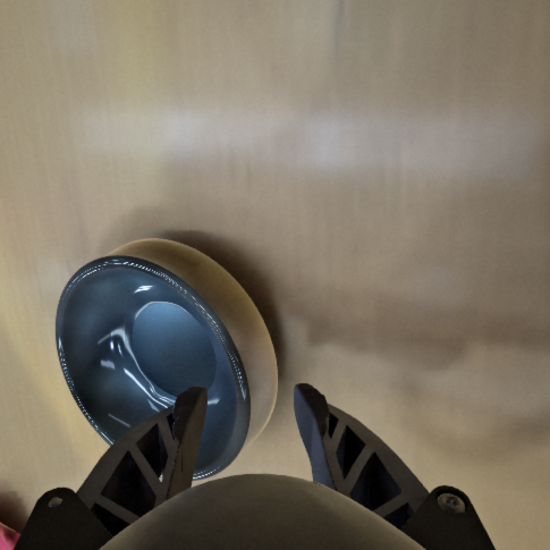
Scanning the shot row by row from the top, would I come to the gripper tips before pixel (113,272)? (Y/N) N
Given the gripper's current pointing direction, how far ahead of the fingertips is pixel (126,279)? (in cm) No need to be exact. 5 cm
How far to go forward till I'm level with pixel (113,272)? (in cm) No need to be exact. 4 cm
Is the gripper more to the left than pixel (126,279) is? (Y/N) N
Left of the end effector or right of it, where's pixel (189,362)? left
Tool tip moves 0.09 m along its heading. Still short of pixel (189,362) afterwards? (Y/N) N
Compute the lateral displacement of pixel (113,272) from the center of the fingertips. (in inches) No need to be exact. left by 2 in
